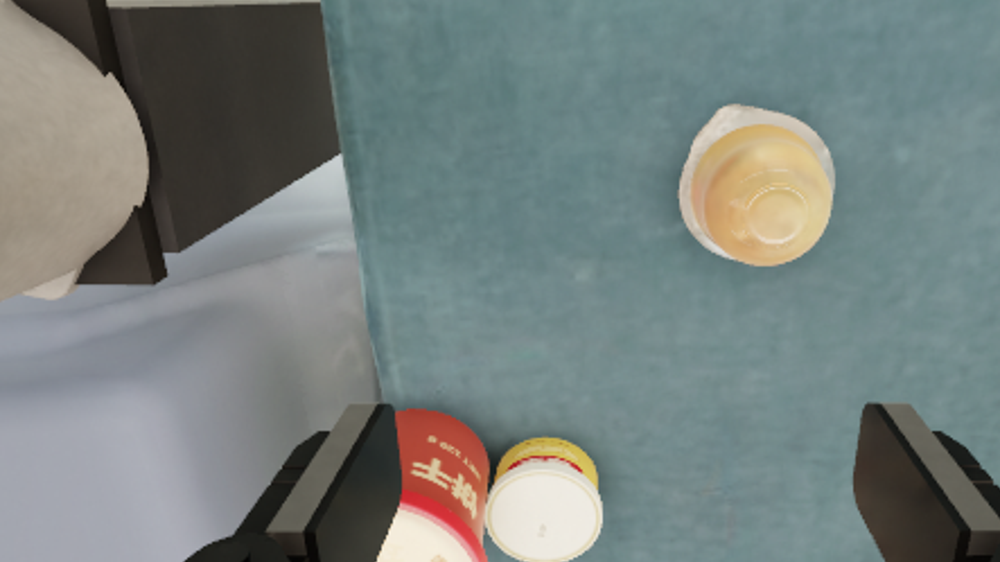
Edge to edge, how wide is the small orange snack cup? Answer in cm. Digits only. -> 8.7
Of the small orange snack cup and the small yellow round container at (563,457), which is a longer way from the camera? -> small yellow round container
